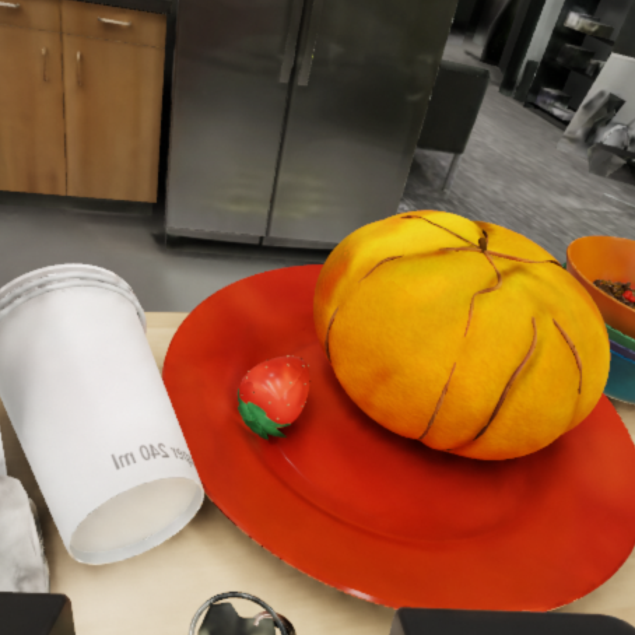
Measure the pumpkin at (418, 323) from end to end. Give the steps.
Actual span: about 14.6 cm
Edges: (313, 296), (608, 374)
Span in pixels = sqrt((608 - 313)^2 + (374 - 296)^2) = 305 px
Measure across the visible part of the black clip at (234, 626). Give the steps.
Actual span: about 2.6 cm
Edges: (190, 626), (293, 626)
Span in pixels = 293 - 190 = 103 px
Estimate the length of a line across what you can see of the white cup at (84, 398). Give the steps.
Actual span: about 13.1 cm
Edges: (40, 268), (137, 555)
Span in pixels = sqrt((137 - 40)^2 + (555 - 268)^2) = 303 px
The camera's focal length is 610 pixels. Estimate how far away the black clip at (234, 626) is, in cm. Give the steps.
Depth = focal length * actual span / span in pixels = 610 * 2.6 / 103 = 15.4 cm
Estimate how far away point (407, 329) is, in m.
0.274
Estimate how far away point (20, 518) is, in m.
0.232
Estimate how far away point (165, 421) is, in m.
0.247
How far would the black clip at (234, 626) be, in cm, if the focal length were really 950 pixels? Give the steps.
Depth = focal length * actual span / span in pixels = 950 * 2.6 / 103 = 24.0 cm
